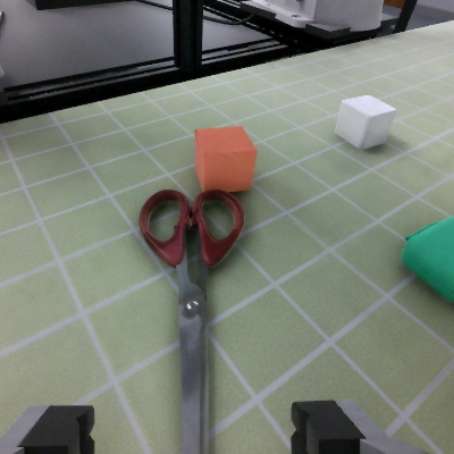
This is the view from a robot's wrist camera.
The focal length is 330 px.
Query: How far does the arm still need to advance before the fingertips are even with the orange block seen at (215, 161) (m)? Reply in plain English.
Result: For the fingertips to be even with the orange block seen at (215, 161), the arm must advance 0.128 m.
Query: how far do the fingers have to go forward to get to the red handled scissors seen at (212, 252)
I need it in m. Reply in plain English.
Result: Along the gripper's pointing direction, the red handled scissors lie ahead of the fingertips by 0.100 m.
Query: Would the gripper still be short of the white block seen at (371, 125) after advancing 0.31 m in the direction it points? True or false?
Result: False.
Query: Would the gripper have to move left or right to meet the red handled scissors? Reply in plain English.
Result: Measured against the claw, the red handled scissors lie right.
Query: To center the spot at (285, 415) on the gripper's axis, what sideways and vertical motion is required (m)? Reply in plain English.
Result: In the tool frame, pointing the fingers straight at the spot at (285, 415) calls for a shift of 0.038 m to the right and 0.027 m down.
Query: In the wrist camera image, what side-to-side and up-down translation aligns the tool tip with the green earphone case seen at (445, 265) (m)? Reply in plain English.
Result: The lateral and vertical move bringing the gripper in line with the green earphone case seen at (445, 265) is 0.131 m to the right and 0.030 m up.
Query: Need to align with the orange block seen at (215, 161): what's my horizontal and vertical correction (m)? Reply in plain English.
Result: The in-plane displacement between the gripper axis and the orange block seen at (215, 161) amounts to 0.016 m to the right and 0.092 m up.
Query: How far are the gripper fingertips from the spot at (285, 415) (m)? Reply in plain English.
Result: The gap from the gripper tips to the spot at (285, 415) is around 0.069 m.
